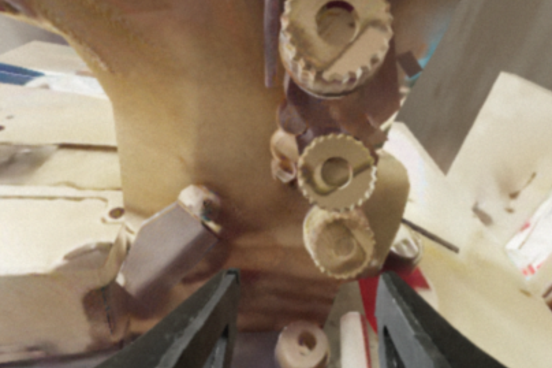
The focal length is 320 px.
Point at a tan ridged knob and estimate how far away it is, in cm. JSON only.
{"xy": [350, 251], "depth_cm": 12.5}
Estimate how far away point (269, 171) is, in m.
0.170
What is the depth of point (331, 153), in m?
0.100
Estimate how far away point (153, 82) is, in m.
0.134
